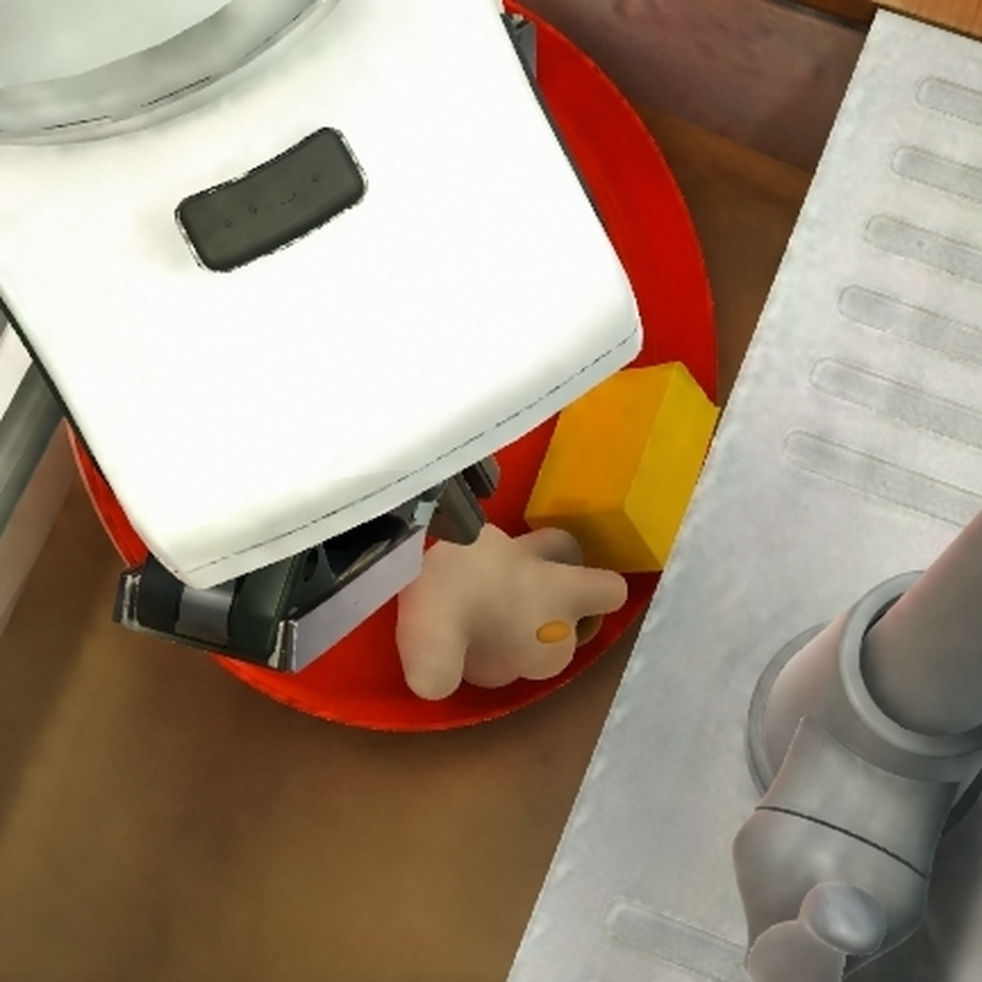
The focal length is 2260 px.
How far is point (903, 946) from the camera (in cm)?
46.1
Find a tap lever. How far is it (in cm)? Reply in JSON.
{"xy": [855, 917], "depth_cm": 35.7}
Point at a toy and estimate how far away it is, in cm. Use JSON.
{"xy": [503, 628], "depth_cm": 53.5}
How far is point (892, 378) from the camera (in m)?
0.496
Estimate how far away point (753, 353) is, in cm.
49.8
